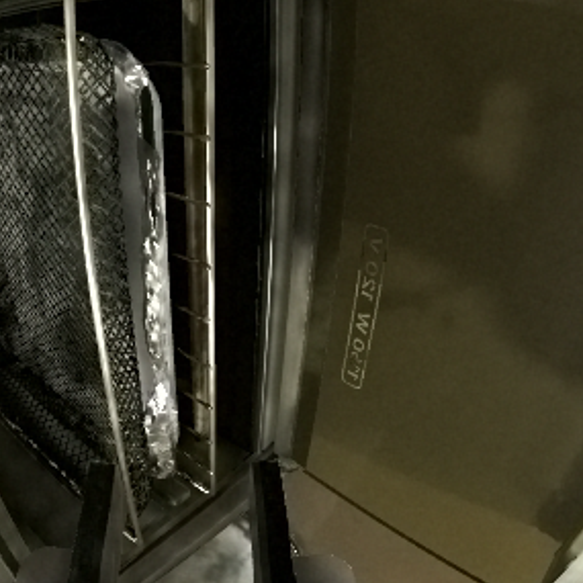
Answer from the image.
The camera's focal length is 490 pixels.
Need to know how much deeper the spot at pixel (x=240, y=68) is than the oven rack seen at (x=207, y=25). I need it in cm. -> 6.0
Please tell me the depth of the frying basket seen at (x=93, y=275) as seen from the camera. I need it in cm. -> 17.5
please estimate depth for the spot at pixel (x=371, y=573)
I need it in cm. -> 43.3
